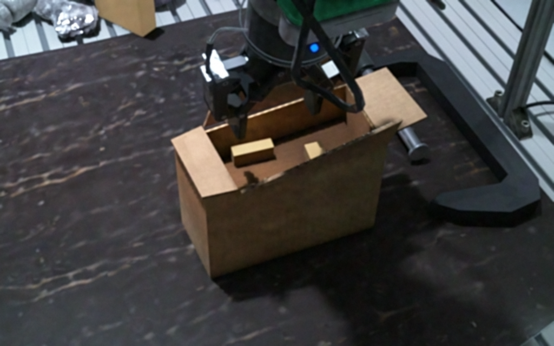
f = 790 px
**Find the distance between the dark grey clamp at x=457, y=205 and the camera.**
82.6 cm

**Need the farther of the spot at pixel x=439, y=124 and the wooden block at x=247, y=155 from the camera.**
the spot at pixel x=439, y=124

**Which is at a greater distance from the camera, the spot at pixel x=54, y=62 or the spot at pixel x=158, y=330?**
the spot at pixel x=54, y=62

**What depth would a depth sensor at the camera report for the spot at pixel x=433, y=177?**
88.2 cm

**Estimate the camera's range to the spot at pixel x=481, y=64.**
102.3 cm

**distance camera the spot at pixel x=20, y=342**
72.8 cm

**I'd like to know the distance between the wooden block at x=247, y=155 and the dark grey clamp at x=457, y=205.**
23.0 cm

